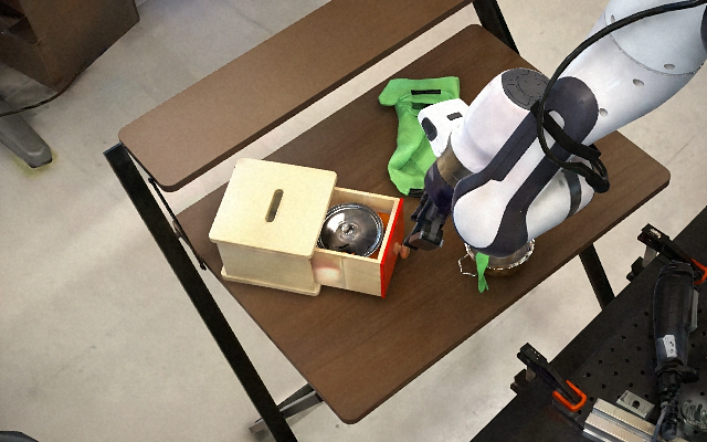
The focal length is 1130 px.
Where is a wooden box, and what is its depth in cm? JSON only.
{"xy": [287, 203], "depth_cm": 158.7}
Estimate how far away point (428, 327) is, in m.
1.58
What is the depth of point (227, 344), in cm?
178.2
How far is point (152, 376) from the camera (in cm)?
238.0
